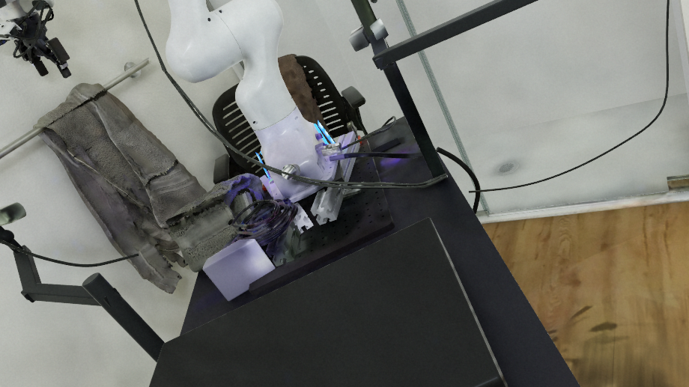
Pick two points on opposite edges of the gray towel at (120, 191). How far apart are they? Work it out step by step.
Real size ≈ 29.6 cm
Opposite edges: (94, 216), (167, 148)
Apparent size = √((167 - 94)² + (216 - 148)²) = 100 px
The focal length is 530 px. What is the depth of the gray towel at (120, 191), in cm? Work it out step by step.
Depth = focal length · real size / apparent size = 530 · 29.6 / 100 = 156.9 cm
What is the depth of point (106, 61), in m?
1.653
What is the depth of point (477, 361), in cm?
52.7
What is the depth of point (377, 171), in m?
1.178
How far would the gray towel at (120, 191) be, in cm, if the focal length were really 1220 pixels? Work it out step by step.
Depth = focal length · real size / apparent size = 1220 · 29.6 / 100 = 361.1 cm
